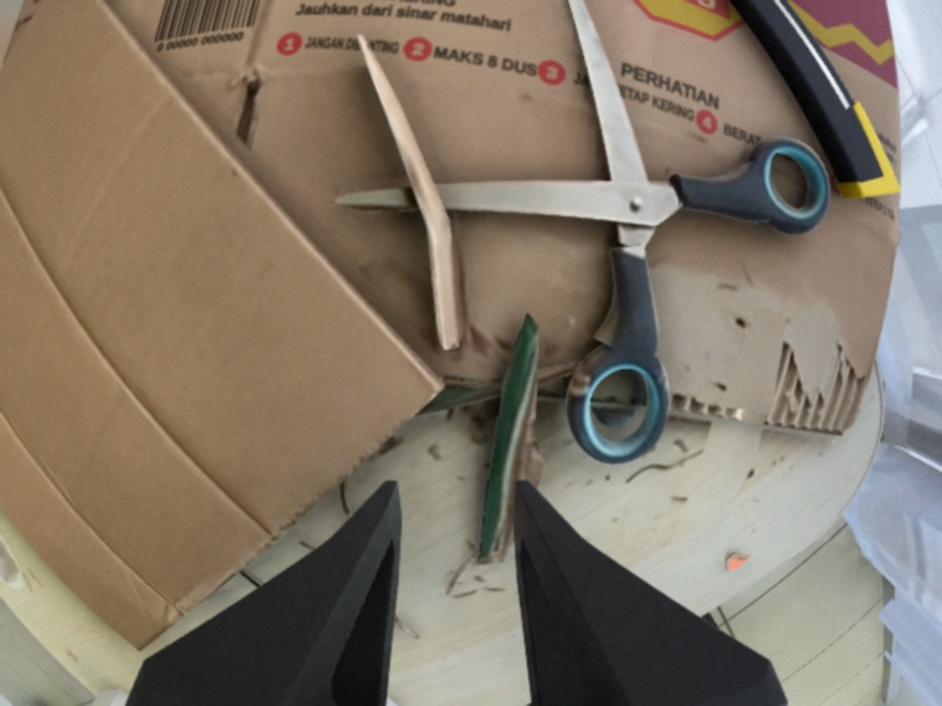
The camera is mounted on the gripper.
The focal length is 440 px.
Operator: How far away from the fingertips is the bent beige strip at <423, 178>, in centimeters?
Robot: Around 8.0 centimeters to the bent beige strip at <423, 178>.
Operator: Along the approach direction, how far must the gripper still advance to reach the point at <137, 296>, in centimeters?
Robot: I'd say 3.3 centimeters.
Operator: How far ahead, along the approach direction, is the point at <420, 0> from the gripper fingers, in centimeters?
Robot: Still 5.4 centimeters.
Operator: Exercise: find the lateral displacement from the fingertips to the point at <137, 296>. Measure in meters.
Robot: 0.104 meters to the left to line up with the point at <137, 296>.
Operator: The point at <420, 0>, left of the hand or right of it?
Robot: Easy: left.
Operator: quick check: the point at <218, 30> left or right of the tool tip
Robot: I'm going with left.
